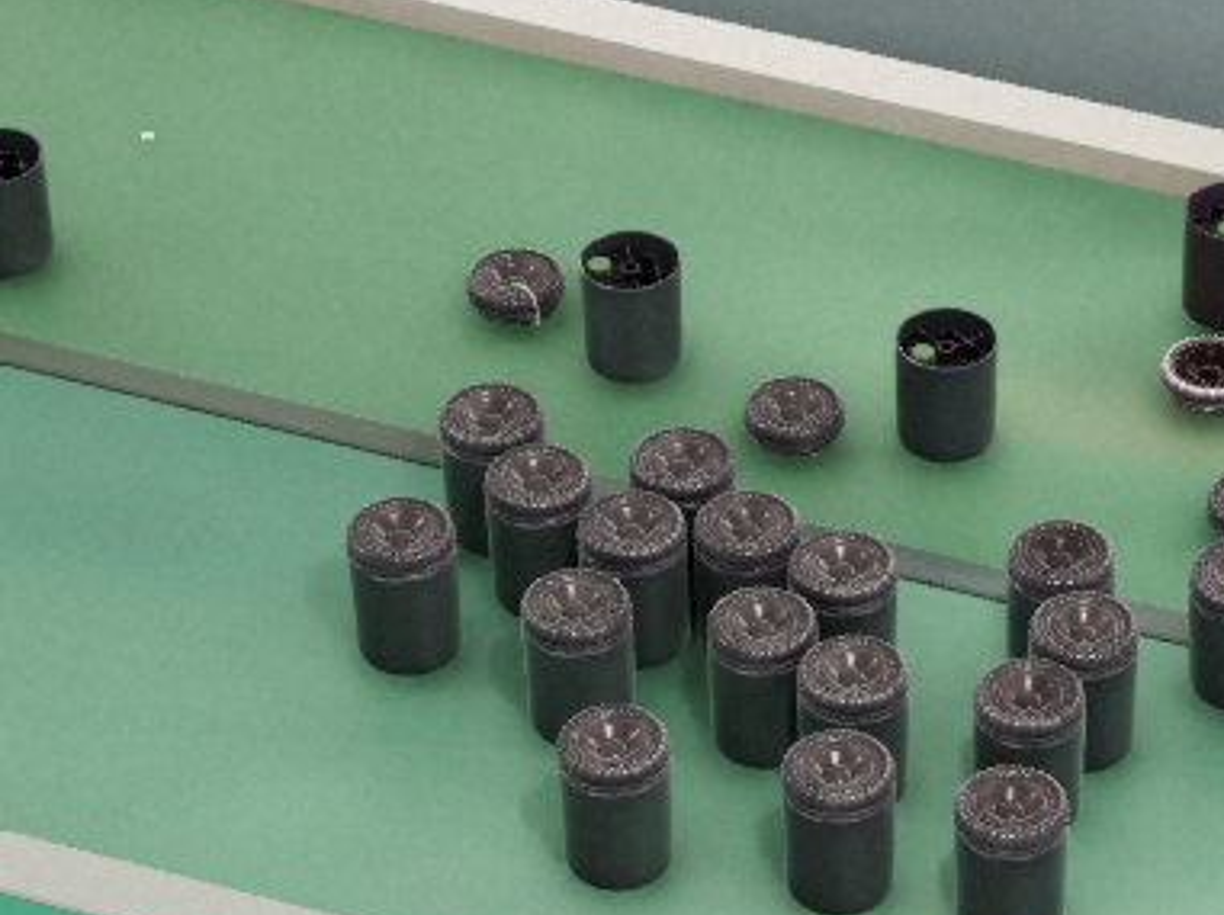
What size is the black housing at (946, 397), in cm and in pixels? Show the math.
Actual size ≈ 9.3 cm
Endpoints: (946, 308), (946, 461)
Apparent size = 461 − 308 = 153 px
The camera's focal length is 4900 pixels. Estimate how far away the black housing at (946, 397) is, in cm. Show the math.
Distance = focal length × actual size ÷ apparent size = 4900 × 9.3 ÷ 153 = 297.8 cm
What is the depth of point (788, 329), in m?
3.051
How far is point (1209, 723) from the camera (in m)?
2.797
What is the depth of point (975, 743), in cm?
269.2
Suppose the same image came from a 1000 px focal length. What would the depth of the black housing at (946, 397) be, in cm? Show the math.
Distance = focal length × actual size ÷ apparent size = 1000 × 9.3 ÷ 153 = 60.8 cm
